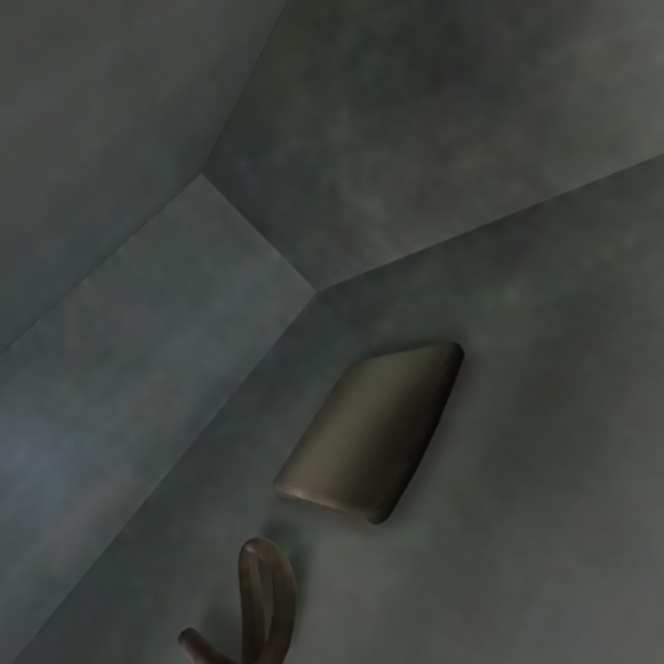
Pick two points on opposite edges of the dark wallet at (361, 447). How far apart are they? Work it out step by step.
True size: about 9.1 cm
Edge pixels: (325, 509), (419, 348)
Size in pixels = sqrt((419 - 325)^2 + (509 - 348)^2) = 186 px
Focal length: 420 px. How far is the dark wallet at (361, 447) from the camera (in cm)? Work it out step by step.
Distance = focal length * true size / size in pixels = 420 * 9.1 / 186 = 20.5 cm
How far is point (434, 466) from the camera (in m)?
0.164
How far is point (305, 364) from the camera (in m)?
0.357
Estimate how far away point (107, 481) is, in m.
0.400
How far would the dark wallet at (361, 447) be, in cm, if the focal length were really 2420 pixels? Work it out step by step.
Distance = focal length * true size / size in pixels = 2420 * 9.1 / 186 = 118.4 cm
